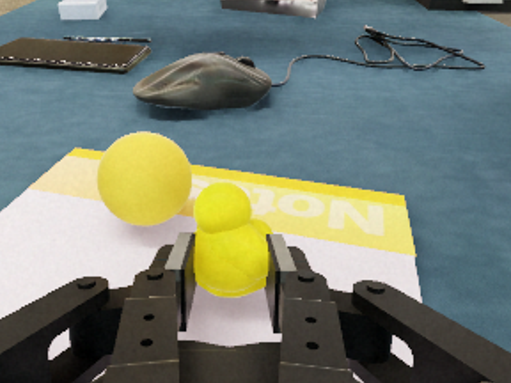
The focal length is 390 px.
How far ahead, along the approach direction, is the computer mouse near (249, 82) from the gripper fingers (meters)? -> 0.179 m.
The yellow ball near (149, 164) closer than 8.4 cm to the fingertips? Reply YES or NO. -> YES.
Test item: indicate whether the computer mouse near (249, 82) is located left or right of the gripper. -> Right.
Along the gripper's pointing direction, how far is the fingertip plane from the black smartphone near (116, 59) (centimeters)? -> 27.5 cm.
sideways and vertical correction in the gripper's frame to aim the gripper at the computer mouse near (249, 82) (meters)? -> 0.014 m to the right; 0.074 m up.
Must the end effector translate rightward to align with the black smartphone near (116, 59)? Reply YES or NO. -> NO.
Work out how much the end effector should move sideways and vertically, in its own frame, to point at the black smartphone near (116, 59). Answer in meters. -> 0.118 m to the left; 0.099 m up.
